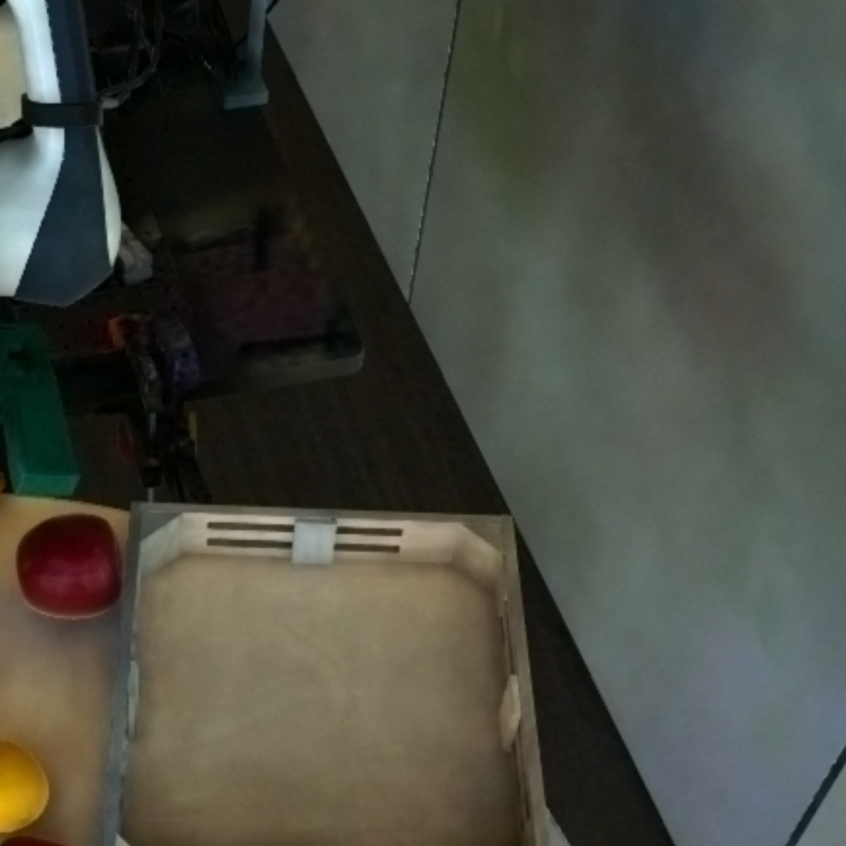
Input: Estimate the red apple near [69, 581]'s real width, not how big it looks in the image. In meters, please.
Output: 0.075 m
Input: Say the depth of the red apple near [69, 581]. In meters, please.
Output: 1.159 m
